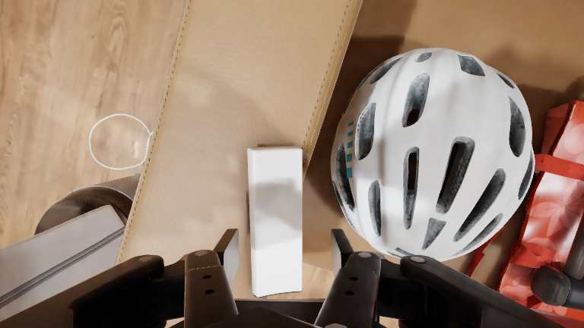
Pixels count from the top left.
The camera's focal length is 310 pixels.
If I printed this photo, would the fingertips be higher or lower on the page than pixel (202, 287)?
higher
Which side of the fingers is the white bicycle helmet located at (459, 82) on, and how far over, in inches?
6.4 to the right
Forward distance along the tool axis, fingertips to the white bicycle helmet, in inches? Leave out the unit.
5.5
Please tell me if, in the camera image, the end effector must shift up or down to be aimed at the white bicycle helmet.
up
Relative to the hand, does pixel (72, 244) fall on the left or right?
left
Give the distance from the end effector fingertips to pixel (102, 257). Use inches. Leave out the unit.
17.2
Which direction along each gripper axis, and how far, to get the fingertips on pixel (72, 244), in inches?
12.0 to the left / 3.6 down / 10.5 forward
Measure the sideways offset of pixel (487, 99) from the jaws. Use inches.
7.3 to the right
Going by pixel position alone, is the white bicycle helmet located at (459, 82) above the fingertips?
yes
